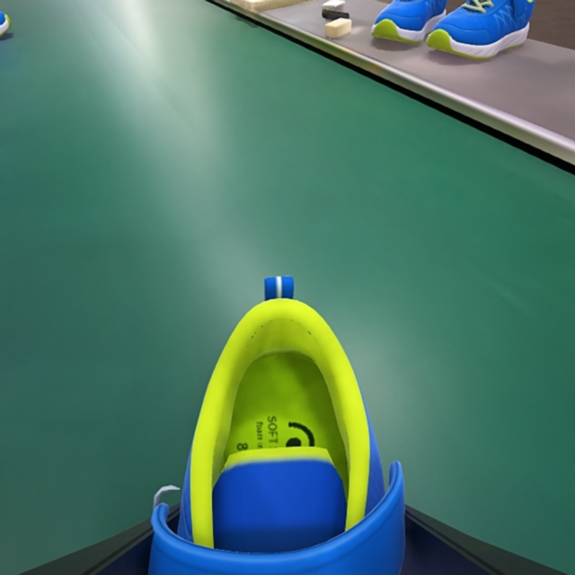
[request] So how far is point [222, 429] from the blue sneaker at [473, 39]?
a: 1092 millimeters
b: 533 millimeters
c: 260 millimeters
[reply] b: 533 millimeters
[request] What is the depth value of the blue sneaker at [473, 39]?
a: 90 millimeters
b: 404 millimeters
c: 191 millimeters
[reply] b: 404 millimeters
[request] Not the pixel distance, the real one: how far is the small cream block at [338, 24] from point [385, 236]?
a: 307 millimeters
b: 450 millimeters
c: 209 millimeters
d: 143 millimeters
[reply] b: 450 millimeters
